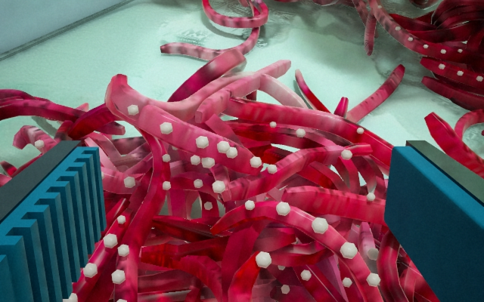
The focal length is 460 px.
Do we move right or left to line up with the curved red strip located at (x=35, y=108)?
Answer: left
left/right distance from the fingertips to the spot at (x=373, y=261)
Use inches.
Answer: right 2.2
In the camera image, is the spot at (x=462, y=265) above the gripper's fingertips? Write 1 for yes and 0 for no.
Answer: 0
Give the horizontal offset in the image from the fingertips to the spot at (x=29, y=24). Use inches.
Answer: left 6.4
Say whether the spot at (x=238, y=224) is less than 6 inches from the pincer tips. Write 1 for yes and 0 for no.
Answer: 1
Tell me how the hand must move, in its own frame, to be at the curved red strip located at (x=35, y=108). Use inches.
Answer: left 4.3, then down 1.0, then forward 6.7
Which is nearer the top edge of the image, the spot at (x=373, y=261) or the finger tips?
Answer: the finger tips
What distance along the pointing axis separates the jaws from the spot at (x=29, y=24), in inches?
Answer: 12.1
